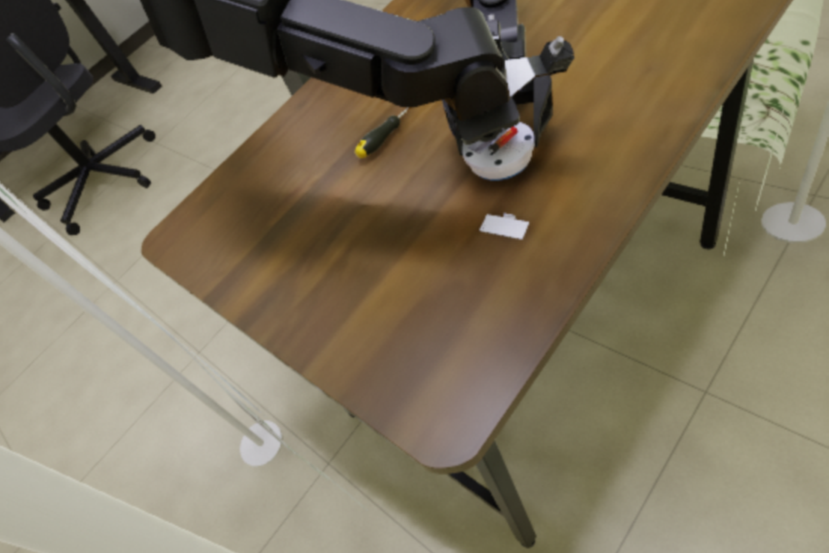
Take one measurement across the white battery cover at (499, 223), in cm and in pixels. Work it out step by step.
True size ≈ 5.1 cm
Endpoints: (484, 220), (525, 229)
Size in the image = √((525 - 484)² + (229 - 220)²) = 42 px
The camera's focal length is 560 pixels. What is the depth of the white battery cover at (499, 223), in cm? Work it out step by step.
Distance from the camera = focal length · true size / size in the image = 560 · 5.1 / 42 = 68.0 cm
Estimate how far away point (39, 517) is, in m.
0.139
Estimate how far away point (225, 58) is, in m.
0.595
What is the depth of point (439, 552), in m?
1.156
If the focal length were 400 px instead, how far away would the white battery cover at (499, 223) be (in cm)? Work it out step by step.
Distance from the camera = focal length · true size / size in the image = 400 · 5.1 / 42 = 48.6 cm
